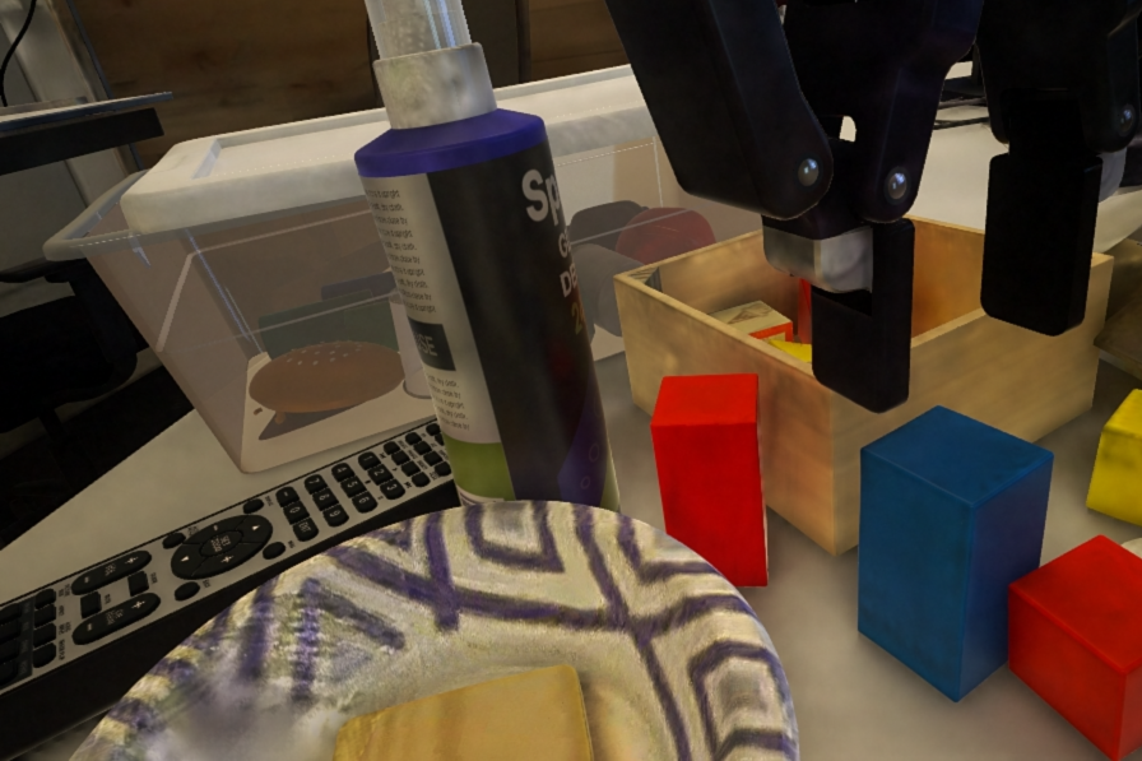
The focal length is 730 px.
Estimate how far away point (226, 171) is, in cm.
32.4
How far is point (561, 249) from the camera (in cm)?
20.3
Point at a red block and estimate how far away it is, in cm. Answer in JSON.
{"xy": [1132, 630], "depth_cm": 15.4}
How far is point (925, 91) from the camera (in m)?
0.114
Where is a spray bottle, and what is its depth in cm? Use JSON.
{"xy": [500, 402], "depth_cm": 20.3}
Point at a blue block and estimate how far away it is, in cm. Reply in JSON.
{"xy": [974, 504], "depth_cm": 15.3}
